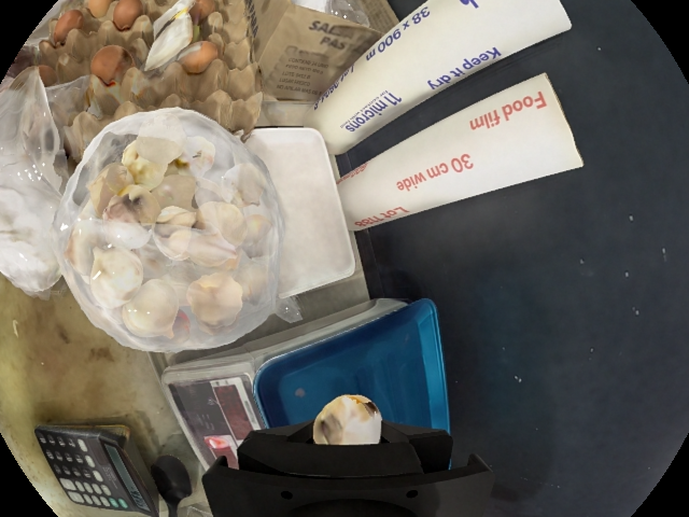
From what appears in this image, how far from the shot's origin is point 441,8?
14.9 cm

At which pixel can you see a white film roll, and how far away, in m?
[464,145], 0.194 m

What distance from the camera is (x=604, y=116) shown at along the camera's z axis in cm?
13.5

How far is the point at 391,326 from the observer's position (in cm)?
28.3

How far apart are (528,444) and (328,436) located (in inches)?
14.05

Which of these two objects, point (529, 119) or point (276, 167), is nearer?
point (529, 119)

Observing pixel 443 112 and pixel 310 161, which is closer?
pixel 443 112

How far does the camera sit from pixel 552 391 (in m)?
0.232

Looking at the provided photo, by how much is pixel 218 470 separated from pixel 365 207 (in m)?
0.299

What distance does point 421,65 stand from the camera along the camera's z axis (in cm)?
20.3

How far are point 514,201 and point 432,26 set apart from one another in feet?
0.650

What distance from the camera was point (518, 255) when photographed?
255 millimetres

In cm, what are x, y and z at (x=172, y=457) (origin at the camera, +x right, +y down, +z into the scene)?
(-17.9, 20.7, 18.0)

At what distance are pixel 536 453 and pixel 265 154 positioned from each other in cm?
57.9

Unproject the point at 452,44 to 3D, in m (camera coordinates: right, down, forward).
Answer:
(0.097, -0.192, 0.170)

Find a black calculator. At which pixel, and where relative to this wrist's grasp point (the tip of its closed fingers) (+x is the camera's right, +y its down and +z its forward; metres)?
(126, 461), offset (-0.215, 0.082, -0.016)

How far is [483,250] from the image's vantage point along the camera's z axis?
0.953 feet

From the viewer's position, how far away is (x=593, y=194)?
0.556ft
